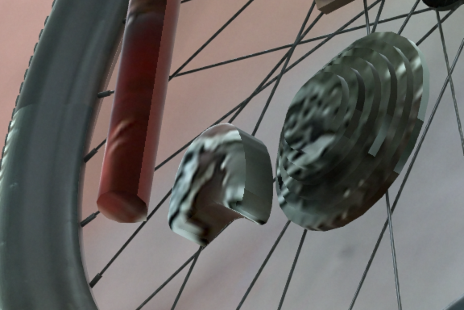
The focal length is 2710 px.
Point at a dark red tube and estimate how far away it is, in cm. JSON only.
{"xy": [136, 157], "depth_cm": 160.0}
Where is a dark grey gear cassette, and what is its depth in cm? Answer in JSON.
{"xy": [362, 144], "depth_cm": 142.1}
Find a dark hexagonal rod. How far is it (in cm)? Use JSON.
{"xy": [332, 2], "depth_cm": 151.1}
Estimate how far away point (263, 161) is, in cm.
151.2
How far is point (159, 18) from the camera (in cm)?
167.2
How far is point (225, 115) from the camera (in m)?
1.644
